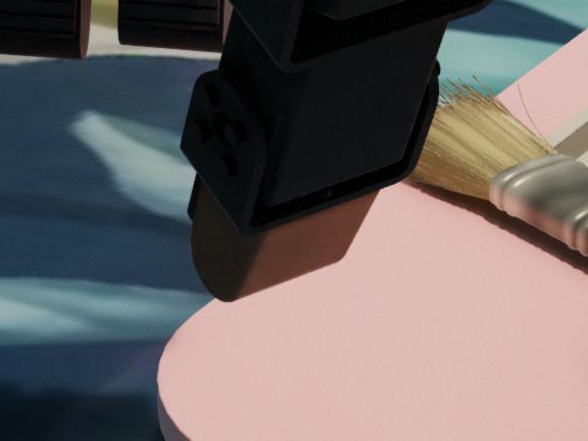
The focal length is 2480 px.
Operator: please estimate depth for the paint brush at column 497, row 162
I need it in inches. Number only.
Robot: 24.7
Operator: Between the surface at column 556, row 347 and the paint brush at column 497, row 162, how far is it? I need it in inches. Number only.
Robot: 3.0
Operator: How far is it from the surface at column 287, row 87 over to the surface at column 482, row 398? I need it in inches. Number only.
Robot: 6.9
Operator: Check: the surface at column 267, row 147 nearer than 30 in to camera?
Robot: Yes
